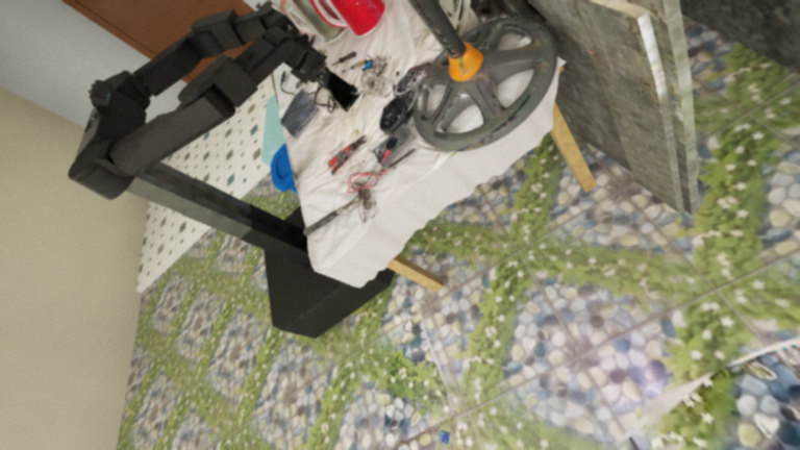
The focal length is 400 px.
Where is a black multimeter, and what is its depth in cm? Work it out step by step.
Location: (391, 145)
Edges: (377, 160), (410, 130)
Size in the image = √((410 − 377)² + (160 − 130)²) = 45 px
Physical size ≈ 13.1 cm
Distance = focal length × physical size ÷ size in the image = 400 × 13.1 ÷ 45 = 116.4 cm
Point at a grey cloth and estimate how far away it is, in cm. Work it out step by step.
Location: (295, 117)
Edges: (286, 128), (311, 99)
Size in the image = √((311 − 286)² + (128 − 99)²) = 38 px
Physical size ≈ 15.5 cm
Distance = focal length × physical size ÷ size in the image = 400 × 15.5 ÷ 38 = 163.2 cm
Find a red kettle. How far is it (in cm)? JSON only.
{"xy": [350, 14], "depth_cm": 148.2}
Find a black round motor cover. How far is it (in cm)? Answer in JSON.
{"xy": [388, 121], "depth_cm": 123.0}
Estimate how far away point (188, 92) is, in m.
0.977
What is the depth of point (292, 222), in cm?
207.4
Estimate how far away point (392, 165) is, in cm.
114.2
